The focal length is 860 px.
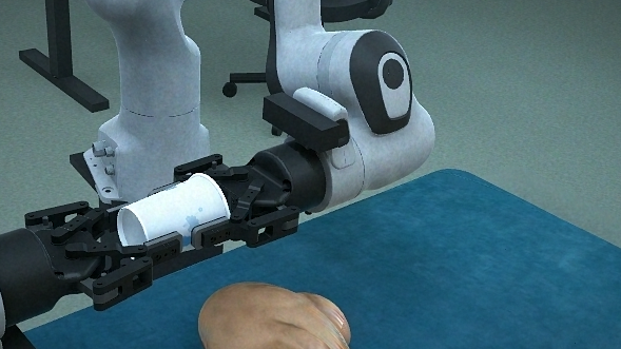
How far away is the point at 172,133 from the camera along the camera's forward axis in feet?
3.89

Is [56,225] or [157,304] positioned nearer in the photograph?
[56,225]

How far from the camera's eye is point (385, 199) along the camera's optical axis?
131.6 cm

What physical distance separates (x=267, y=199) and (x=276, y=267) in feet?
1.03

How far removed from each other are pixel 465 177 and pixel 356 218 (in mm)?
240

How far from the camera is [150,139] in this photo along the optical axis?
46.63 inches

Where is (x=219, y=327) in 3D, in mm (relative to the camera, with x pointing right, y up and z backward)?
(-92, -155, -867)

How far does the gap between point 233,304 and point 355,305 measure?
239mm

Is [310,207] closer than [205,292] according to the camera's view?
Yes

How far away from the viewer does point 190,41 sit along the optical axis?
1165 mm

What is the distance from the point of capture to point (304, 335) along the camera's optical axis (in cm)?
85.6

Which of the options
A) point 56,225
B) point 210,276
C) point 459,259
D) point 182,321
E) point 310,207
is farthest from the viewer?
point 459,259

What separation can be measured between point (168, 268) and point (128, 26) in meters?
0.38

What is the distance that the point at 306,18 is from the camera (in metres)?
0.99

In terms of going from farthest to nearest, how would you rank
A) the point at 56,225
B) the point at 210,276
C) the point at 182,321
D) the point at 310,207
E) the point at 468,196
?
the point at 468,196
the point at 210,276
the point at 182,321
the point at 310,207
the point at 56,225

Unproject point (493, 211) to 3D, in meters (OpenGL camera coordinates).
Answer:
(0.282, -0.057, -1.312)

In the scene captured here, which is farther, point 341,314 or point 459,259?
point 459,259

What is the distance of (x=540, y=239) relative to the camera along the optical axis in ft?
4.10

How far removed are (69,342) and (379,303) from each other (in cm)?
37.9

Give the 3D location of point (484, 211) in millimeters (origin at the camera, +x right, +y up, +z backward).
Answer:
(267, -57, -1309)

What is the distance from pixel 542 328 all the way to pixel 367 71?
417mm

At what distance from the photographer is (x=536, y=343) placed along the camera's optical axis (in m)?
1.04

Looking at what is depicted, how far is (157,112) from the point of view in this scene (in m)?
1.17
